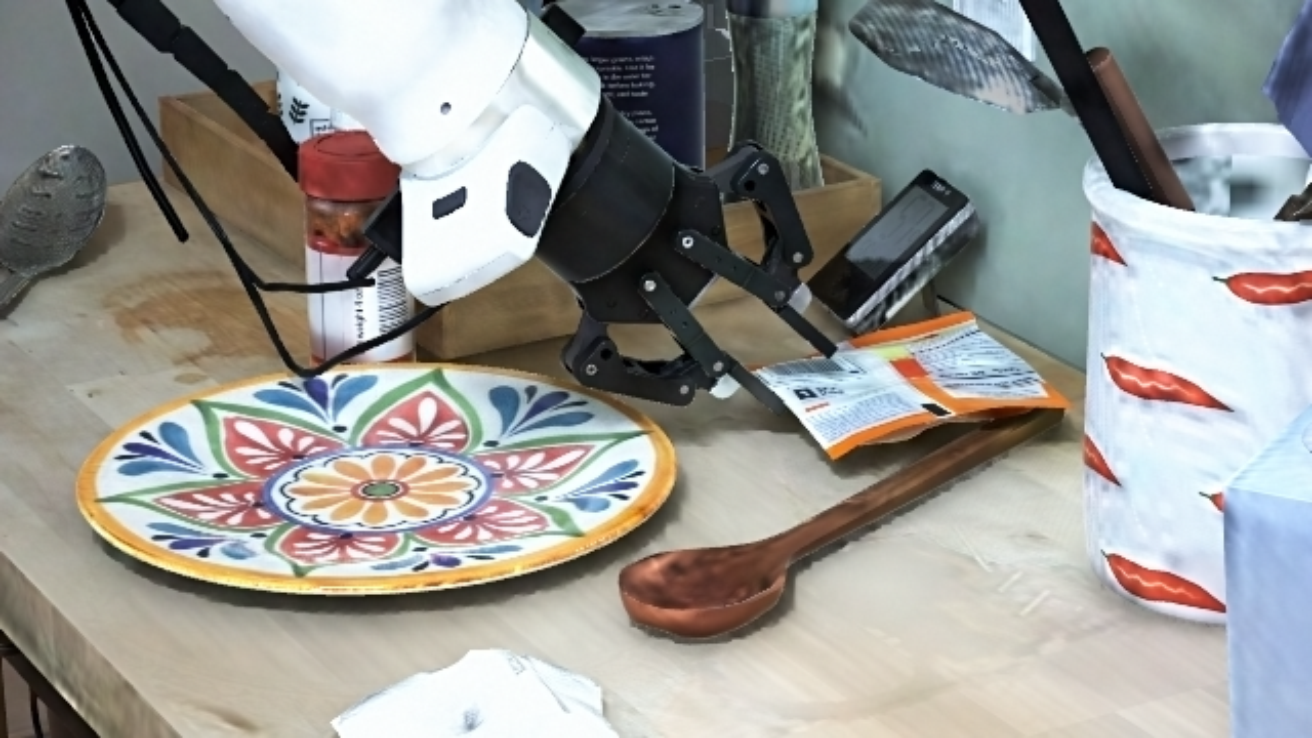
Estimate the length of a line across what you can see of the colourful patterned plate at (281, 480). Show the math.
True size ≈ 26.6 cm
Edge pixels: (77, 478), (675, 478)
Apparent size = 675 − 77 = 598 px
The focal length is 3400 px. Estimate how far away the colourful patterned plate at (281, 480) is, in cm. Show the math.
Distance = focal length × true size ÷ apparent size = 3400 × 26.6 ÷ 598 = 151.2 cm
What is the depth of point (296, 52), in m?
1.419
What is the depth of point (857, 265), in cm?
173.3
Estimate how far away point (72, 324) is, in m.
1.756
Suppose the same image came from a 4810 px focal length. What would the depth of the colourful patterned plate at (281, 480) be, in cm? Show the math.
Distance = focal length × true size ÷ apparent size = 4810 × 26.6 ÷ 598 = 214.0 cm
